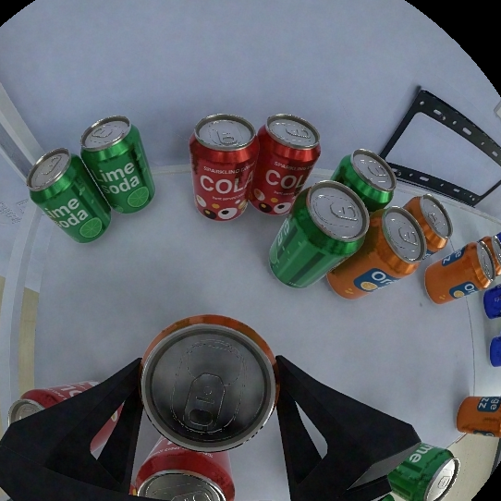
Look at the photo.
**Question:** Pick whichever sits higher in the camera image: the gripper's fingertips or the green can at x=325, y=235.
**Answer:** the green can at x=325, y=235

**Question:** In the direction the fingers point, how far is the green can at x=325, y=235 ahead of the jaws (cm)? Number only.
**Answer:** 6.2

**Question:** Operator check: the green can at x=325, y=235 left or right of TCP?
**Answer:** right

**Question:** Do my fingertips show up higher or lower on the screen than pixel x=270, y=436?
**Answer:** higher

